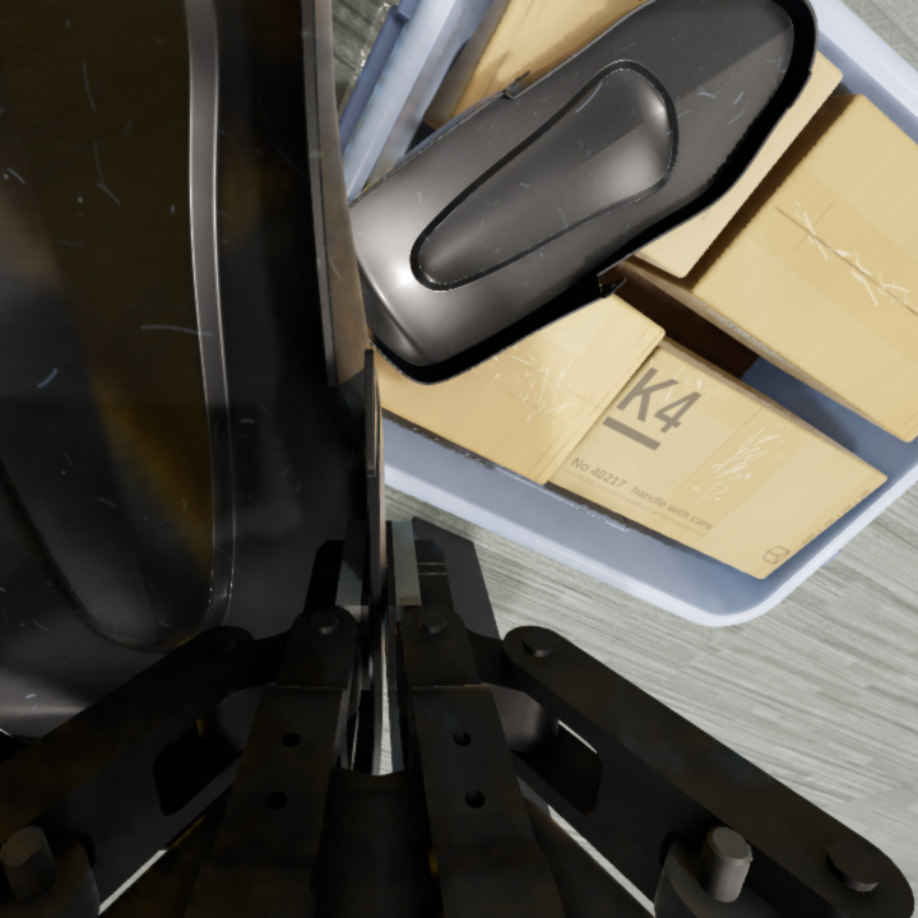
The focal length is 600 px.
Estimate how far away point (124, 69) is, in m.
0.11
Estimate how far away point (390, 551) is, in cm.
13.7
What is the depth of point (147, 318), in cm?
13.7
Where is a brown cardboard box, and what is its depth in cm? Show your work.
Location: (663, 440)
Edge pixels: (680, 541), (767, 396)
Size in the image = sqrt((767 - 680)^2 + (541 - 396)^2) = 169 px
True size: about 16.0 cm
Depth = focal length * true size / size in the image = 600 * 16.0 / 169 = 56.8 cm
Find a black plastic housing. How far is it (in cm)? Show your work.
Location: (449, 227)
Edge pixels: (526, 71), (639, 250)
Size in the image = sqrt((639 - 526)^2 + (250 - 71)^2) = 212 px
True size: about 13.5 cm
Depth = focal length * true size / size in the image = 600 * 13.5 / 212 = 38.2 cm
